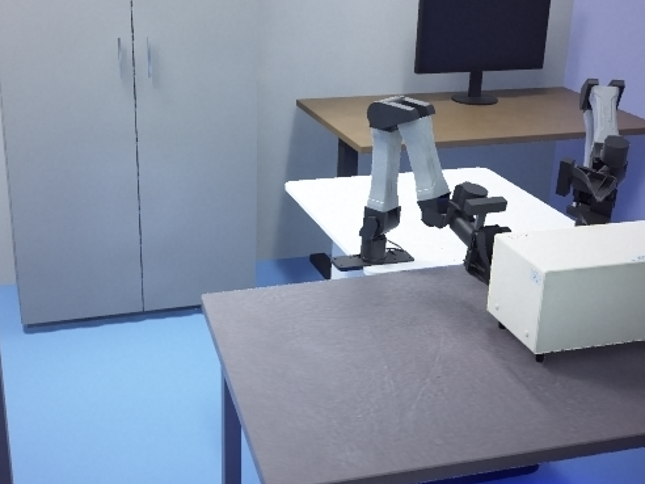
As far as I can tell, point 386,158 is 2.21 m from the camera.
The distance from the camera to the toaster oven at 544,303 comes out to 1.82 m.
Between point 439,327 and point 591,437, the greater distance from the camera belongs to point 439,327.
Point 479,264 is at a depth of 2.05 m.
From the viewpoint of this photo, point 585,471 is 2.86 m away.
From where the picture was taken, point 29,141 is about 3.29 m away.
